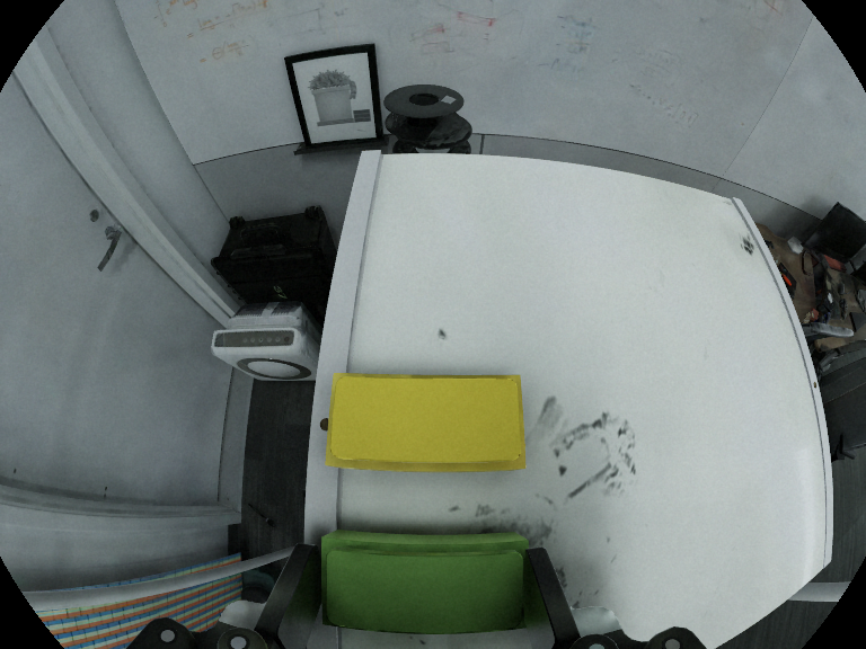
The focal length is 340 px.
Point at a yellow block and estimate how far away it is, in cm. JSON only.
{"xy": [484, 432], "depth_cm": 9.8}
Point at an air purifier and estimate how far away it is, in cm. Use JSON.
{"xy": [250, 329], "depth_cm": 115.8}
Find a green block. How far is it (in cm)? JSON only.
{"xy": [364, 598], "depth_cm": 7.5}
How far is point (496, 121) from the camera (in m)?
0.935
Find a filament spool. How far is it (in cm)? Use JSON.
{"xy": [421, 119], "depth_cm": 72.7}
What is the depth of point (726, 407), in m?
0.121
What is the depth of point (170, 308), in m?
1.076
